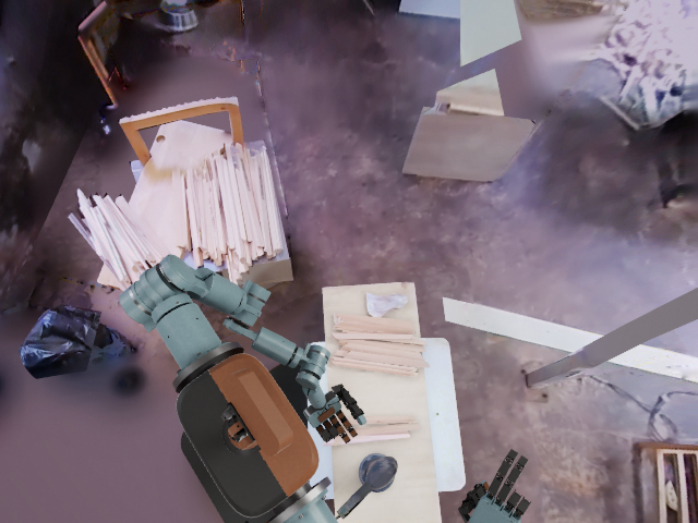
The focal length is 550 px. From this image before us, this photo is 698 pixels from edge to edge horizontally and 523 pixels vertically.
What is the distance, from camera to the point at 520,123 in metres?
2.215

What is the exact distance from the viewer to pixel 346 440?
1.743m

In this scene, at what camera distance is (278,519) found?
104.2cm

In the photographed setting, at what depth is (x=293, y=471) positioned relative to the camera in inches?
41.28

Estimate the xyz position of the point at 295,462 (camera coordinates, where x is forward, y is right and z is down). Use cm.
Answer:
(105.4, -10.3, 38.5)

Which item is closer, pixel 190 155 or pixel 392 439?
pixel 392 439

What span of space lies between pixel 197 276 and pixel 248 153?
0.893 m

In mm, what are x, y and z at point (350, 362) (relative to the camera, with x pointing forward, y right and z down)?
(1866, 6, 342)

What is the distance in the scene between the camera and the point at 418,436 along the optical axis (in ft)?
5.950

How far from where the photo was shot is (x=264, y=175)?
6.685 feet

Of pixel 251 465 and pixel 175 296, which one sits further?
pixel 175 296

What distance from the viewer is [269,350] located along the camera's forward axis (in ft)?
4.813

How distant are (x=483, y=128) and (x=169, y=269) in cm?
152.9

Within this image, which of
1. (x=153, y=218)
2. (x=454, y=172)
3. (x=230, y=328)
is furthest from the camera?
(x=454, y=172)

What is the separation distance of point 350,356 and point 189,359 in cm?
78.3

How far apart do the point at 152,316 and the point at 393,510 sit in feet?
3.324

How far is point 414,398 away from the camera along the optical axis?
6.090 feet
